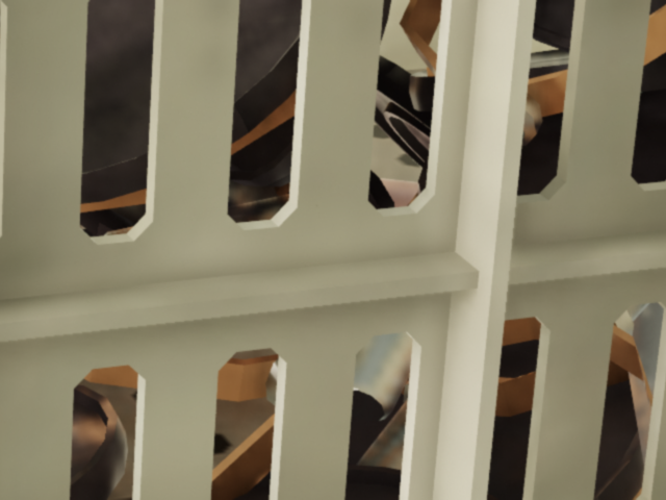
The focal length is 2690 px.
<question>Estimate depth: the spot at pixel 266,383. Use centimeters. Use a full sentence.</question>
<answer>Seen from the camera, the spot at pixel 266,383 lies at a depth of 46 centimetres.</answer>
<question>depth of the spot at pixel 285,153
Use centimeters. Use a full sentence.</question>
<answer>Along the camera's viewing axis, the spot at pixel 285,153 is 46 centimetres out.</answer>
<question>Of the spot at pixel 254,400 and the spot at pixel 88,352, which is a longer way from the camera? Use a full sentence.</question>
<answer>Between the spot at pixel 254,400 and the spot at pixel 88,352, the object deeper in the scene is the spot at pixel 254,400.</answer>
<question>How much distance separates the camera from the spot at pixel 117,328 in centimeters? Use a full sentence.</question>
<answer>In camera coordinates, the spot at pixel 117,328 has a depth of 27 centimetres.</answer>
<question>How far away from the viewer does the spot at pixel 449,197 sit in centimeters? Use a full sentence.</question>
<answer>The camera is separated from the spot at pixel 449,197 by 29 centimetres.</answer>
